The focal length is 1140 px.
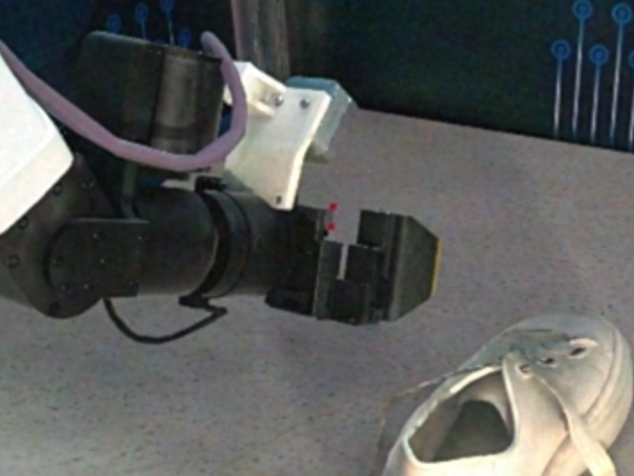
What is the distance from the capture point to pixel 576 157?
1.029 metres

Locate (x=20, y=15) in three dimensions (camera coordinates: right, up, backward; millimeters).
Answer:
(-232, 175, -944)

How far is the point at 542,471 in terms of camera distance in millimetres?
575

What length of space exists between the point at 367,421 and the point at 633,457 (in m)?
0.162

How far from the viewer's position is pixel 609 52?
1015 millimetres

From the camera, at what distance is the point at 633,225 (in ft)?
2.963

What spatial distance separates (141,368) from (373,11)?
507 mm

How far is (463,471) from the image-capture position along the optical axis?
52.0 cm

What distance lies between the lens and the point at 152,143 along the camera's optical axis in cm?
56.0

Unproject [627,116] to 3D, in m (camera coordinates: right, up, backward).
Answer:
(0.284, 0.111, -1.031)

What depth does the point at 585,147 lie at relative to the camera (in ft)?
3.442

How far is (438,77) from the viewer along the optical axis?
112.5 cm

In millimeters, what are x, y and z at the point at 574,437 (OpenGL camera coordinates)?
(131, -102, -571)

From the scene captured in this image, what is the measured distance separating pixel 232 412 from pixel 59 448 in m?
0.105

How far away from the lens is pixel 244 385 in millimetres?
743
